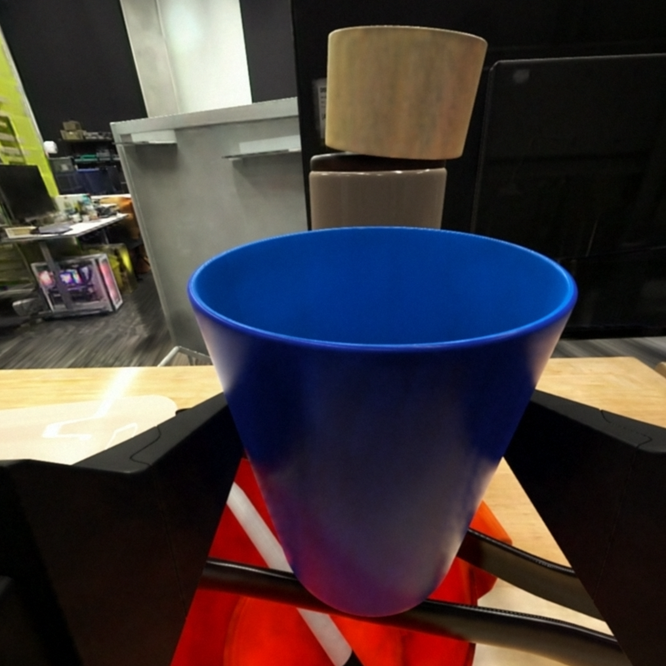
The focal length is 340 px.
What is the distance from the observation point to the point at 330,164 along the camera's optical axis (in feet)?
0.504

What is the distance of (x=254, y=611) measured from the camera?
19.3cm

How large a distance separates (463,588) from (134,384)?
38.8 centimetres

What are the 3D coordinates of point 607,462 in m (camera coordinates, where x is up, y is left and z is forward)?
(-0.025, -0.052, 0.064)

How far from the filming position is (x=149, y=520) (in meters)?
0.057

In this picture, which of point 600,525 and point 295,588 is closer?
point 600,525

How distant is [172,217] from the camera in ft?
5.172

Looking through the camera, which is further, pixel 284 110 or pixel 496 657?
pixel 284 110

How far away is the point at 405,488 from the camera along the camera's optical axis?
6.2 centimetres

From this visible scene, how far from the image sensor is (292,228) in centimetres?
125.8

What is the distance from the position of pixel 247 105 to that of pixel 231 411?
1.348 metres

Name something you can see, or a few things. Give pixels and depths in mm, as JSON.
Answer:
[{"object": "blue cup", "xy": [454, 331], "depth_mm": 112}, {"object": "beige tape roll", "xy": [392, 75], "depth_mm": 123}]

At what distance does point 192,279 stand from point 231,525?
0.180 meters

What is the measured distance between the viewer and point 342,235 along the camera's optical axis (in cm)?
11.6

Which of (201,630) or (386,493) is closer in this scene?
(386,493)

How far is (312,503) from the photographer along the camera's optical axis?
69mm

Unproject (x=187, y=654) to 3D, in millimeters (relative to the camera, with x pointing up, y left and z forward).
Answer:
(-146, 66, 154)

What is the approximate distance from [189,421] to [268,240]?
57 millimetres
